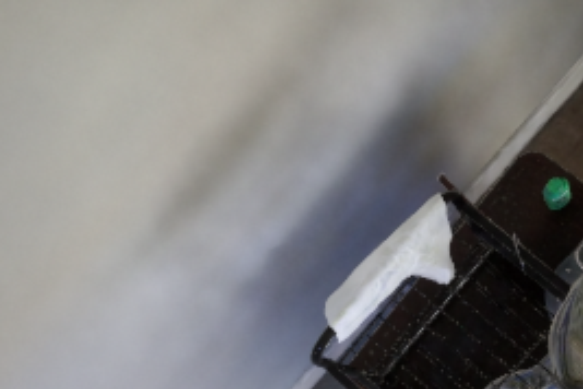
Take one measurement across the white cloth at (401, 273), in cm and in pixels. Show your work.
True span ≈ 19.9 cm
Endpoints: (336, 334), (449, 230)
Span in the image = √((449 − 336)² + (334 − 230)²) = 154 px
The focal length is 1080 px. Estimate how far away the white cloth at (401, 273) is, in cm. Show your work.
Depth = focal length × true span ÷ span in the image = 1080 × 19.9 ÷ 154 = 139.6 cm
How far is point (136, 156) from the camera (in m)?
1.376
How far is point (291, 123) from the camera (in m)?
1.635
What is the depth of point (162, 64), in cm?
128.1
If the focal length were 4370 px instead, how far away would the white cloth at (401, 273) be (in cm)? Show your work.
Depth = focal length × true span ÷ span in the image = 4370 × 19.9 ÷ 154 = 564.7 cm
